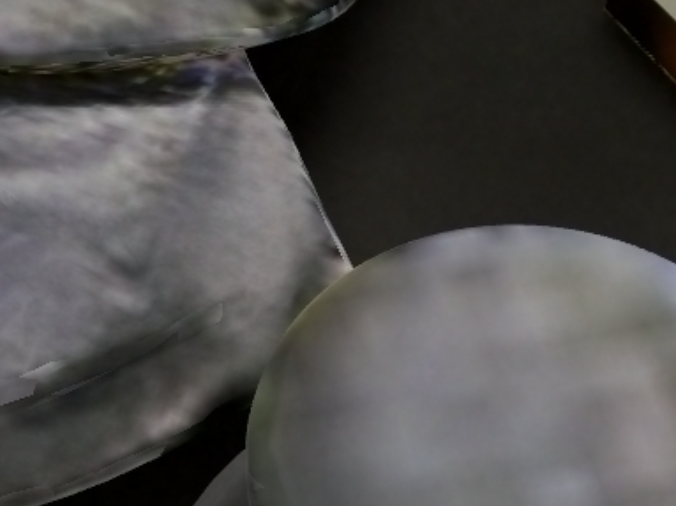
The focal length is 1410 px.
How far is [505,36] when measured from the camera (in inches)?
15.75

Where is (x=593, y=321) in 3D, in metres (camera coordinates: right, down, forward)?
(0.014, 0.004, 0.076)

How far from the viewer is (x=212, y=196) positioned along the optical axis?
0.306 meters

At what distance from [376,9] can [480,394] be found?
34.5 centimetres

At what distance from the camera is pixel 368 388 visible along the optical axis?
74 millimetres

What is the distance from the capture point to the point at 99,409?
0.275 m

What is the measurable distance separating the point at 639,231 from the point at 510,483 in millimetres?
285

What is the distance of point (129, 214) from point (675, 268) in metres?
0.222

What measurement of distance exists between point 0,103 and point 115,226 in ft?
0.143

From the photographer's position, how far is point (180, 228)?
296mm

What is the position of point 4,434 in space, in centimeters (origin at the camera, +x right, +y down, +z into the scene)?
(-6.3, 3.4, 26.8)

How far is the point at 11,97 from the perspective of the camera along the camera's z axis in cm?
31.2

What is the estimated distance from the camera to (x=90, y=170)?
0.296 meters

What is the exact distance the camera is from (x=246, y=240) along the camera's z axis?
0.985 feet

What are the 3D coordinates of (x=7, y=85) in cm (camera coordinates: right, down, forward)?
(-7.5, -3.8, 31.8)

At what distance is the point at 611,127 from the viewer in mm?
373

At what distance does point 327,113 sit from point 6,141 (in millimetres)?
109

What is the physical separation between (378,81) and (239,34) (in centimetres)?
6.5
